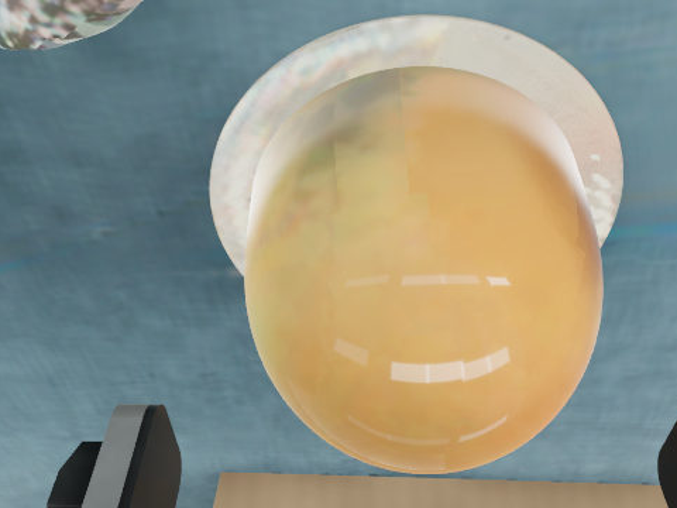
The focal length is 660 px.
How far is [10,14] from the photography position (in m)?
0.089

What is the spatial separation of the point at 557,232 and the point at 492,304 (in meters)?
0.018

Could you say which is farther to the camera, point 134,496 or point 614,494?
point 614,494

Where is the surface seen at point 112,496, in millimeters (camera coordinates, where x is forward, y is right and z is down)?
(94, -32, 34)

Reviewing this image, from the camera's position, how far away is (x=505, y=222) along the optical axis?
0.335 feet

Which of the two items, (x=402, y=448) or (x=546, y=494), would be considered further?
(x=546, y=494)

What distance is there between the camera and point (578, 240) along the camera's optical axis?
0.110m

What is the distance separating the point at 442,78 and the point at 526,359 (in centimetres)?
5.4

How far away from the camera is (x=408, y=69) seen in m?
0.124

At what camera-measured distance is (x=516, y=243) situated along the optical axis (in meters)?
0.101

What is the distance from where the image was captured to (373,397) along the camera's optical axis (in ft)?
0.338

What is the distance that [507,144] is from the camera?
111mm

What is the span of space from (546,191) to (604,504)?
16.1 cm

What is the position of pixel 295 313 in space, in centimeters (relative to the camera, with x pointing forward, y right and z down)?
(10.8, -0.7, 1.0)

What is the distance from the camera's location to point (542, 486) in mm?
230

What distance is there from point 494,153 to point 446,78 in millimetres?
21

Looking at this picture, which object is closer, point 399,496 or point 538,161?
point 538,161

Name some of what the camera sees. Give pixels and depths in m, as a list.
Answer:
- jelly cup (398,219): 0.102 m
